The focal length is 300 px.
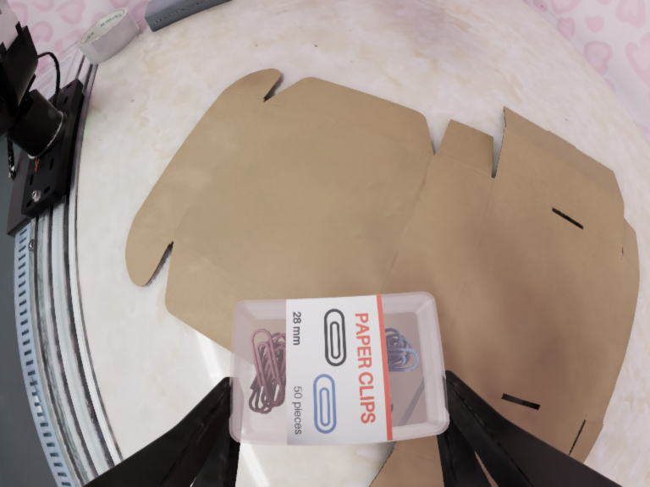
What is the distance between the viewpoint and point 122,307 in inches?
7.67

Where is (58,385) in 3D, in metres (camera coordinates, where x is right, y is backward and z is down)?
(-0.246, -0.174, 0.131)

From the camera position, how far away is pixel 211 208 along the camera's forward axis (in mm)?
209

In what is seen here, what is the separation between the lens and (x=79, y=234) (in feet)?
0.707

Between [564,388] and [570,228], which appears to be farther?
[570,228]

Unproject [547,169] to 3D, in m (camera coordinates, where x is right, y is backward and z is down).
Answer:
(0.185, -0.195, -0.062)

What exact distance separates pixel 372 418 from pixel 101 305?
231 mm

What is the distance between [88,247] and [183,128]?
5.56 inches

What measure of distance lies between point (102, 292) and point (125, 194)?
3.54 inches

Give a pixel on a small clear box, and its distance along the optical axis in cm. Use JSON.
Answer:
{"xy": [370, 363], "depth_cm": 8.7}

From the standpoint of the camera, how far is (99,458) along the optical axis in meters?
0.155

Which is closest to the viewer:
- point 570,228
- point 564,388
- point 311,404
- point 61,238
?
point 311,404

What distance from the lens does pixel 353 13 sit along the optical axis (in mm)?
286

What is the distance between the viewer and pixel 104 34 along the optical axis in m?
0.260

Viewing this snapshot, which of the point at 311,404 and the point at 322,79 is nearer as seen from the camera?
the point at 311,404

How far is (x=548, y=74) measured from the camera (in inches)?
9.93

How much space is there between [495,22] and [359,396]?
1.525 ft

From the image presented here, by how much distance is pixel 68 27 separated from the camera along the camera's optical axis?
304 mm
